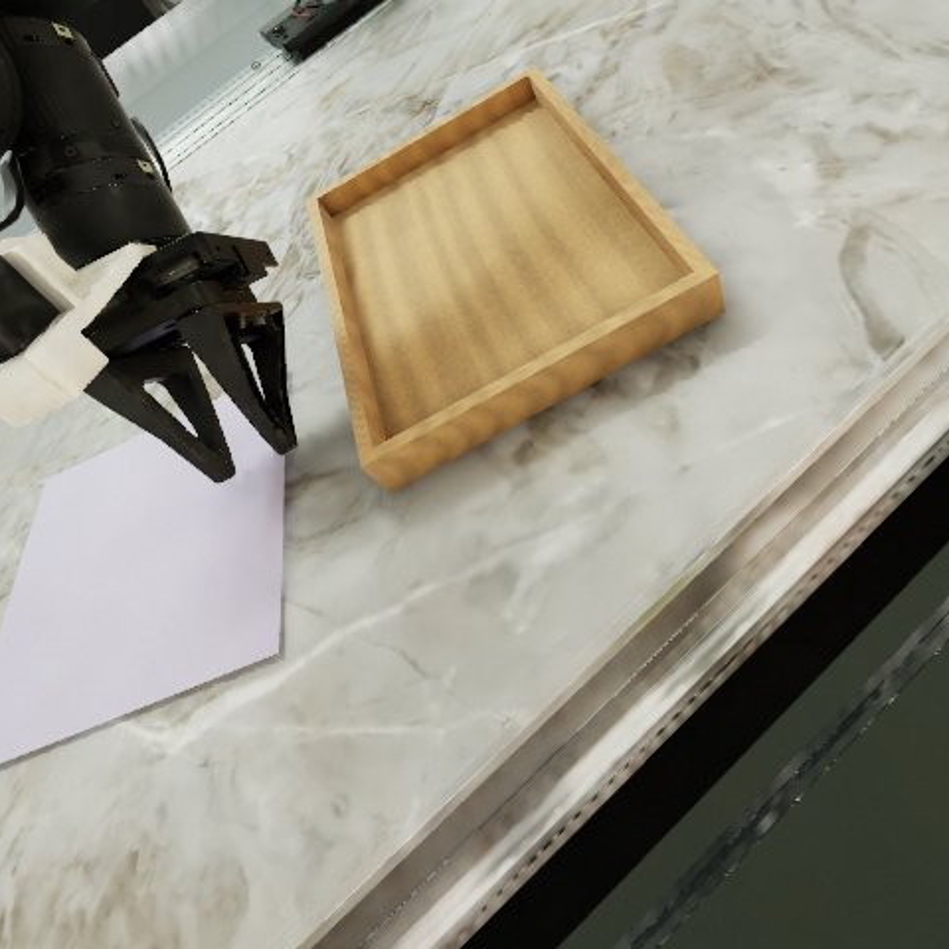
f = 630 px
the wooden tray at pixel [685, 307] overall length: 18 cm
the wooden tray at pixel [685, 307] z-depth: 30 cm
